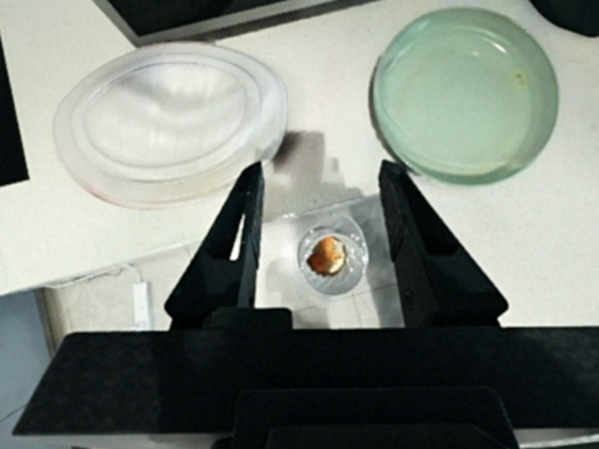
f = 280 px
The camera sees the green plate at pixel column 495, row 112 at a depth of 32 cm.
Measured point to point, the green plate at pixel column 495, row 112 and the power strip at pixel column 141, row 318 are 128 cm apart.
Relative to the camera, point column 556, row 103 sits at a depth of 29 cm.
